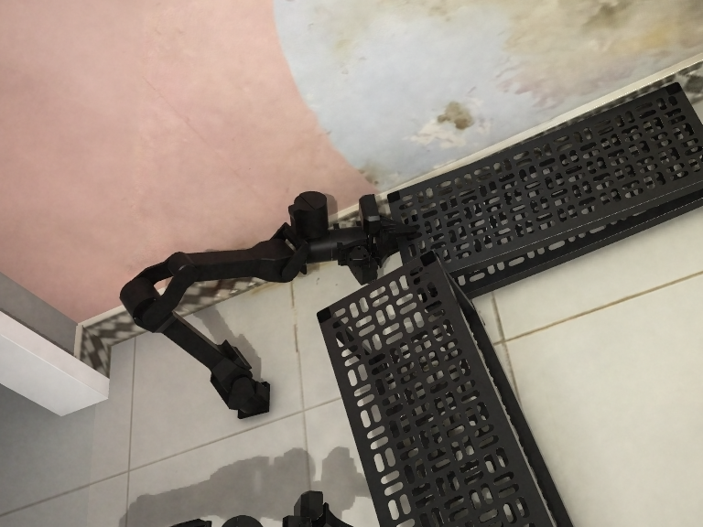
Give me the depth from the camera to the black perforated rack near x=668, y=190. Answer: roughly 4.7 ft
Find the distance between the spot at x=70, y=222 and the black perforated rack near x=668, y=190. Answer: roughly 3.5 ft
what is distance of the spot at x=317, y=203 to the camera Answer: roughly 5.0 ft
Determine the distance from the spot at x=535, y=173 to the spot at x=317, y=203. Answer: roughly 1.5 ft
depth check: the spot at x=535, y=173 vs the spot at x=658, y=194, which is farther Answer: the spot at x=535, y=173
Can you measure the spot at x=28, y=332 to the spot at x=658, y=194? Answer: roughly 4.0 ft
